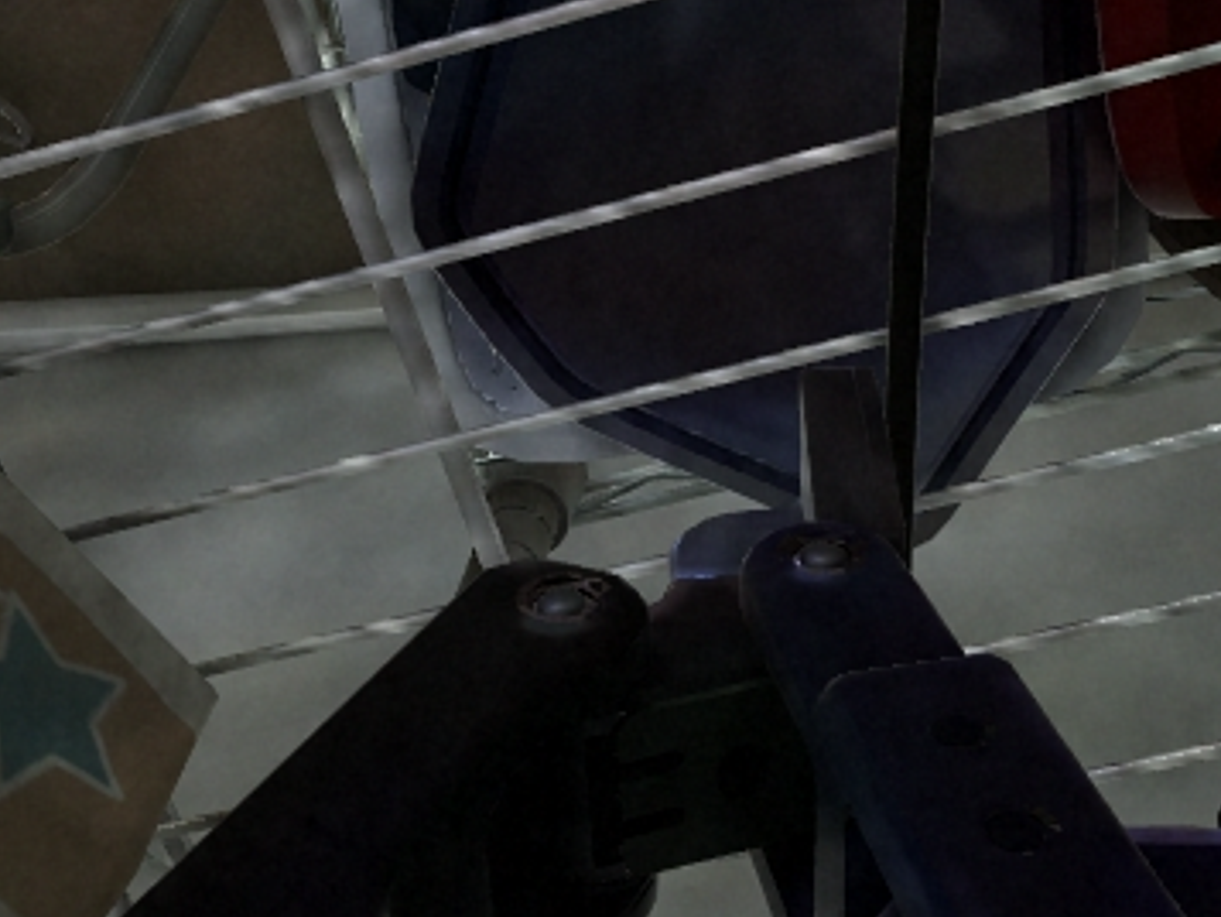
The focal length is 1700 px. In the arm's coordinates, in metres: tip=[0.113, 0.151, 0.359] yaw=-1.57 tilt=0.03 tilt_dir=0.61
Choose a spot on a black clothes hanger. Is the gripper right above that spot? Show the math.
Black clothes hanger: pixel (911, 289)
Going straight down, the gripper lands at: (886, 6)
Gap right in the picture ≈ -0.007 m
Gap up in the picture ≈ -0.013 m
Picture right, in the arm's axes = (cos(yaw), sin(yaw)) = (cos(-1.57), sin(-1.57)) = (0.001, -1.000)
Picture up, in the arm's axes = (-sin(yaw), cos(yaw)) = (1.000, 0.001)
Move = gap right × picture right + gap up × picture up = -0.007 × (0.001, -1.000) + (-0.013) × (1.000, 0.001) = (-0.013, 0.007) m
Target = tip + move = (0.113, 0.151) + (-0.013, 0.007) = (0.100, 0.158) m
Length of the move = √((-0.013)² + 0.007²) = 0.015 m
Lined up (within 0.02 m)? 0.015 < 0.02, so yes
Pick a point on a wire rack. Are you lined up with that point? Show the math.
Wire rack: pixel (531, 508)
Going straight down, the gripper lands at: (886, 6)
Gap right in the picture ≈ -0.112 m
Gap up in the picture ≈ -0.189 m
Picture right, in the arm's axes = (cos(yaw), sin(yaw)) = (cos(-1.57), sin(-1.57)) = (0.001, -1.000)
Picture up, in the arm's axes = (-sin(yaw), cos(yaw)) = (1.000, 0.001)
Move = gap right × picture right + gap up × picture up = -0.112 × (0.001, -1.000) + (-0.189) × (1.000, 0.001) = (-0.189, 0.112) m
Target = tip + move = (0.113, 0.151) + (-0.189, 0.112) = (-0.076, 0.263) m
Length of the move = √((-0.189)² + 0.112²) = 0.220 m
Lined up (within 0.02 m)? 0.220 ≥ 0.02, so no
